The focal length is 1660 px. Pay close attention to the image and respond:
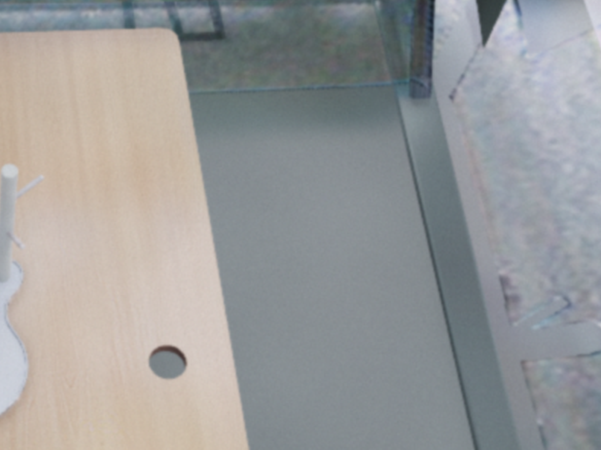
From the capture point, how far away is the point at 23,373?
2.137 meters

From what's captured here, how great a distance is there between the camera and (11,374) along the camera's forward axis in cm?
213.2

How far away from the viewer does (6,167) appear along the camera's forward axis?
199.8 cm

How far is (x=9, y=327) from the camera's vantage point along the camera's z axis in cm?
216.5

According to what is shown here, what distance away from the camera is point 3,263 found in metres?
2.161
